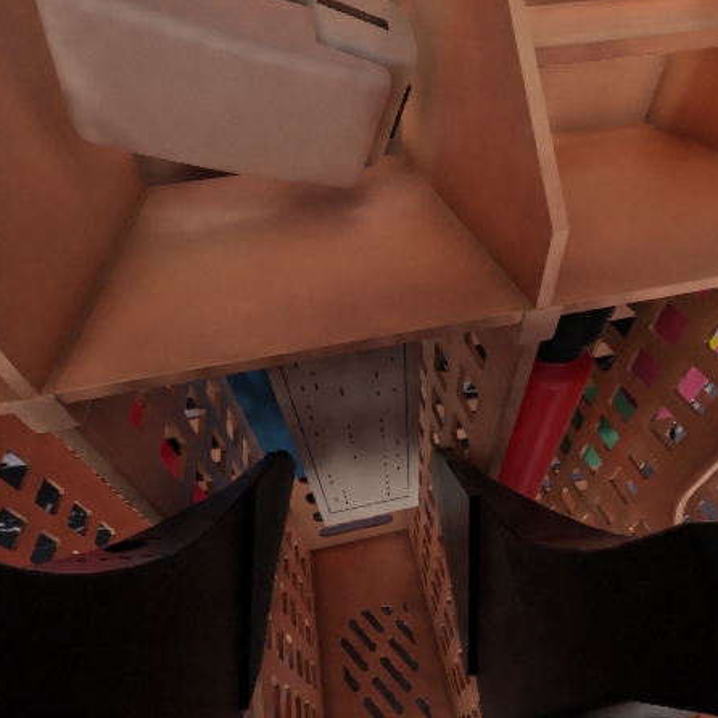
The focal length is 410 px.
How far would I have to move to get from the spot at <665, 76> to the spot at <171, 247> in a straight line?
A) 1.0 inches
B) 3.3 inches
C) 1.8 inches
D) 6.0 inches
D
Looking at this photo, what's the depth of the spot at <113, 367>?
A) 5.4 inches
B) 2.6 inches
B
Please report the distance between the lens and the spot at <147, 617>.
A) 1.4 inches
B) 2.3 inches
B
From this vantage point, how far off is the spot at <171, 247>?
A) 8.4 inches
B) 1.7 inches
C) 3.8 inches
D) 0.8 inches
C
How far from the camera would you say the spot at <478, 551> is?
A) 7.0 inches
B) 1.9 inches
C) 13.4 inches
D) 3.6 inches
D
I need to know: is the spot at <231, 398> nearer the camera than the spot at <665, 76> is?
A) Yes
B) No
B
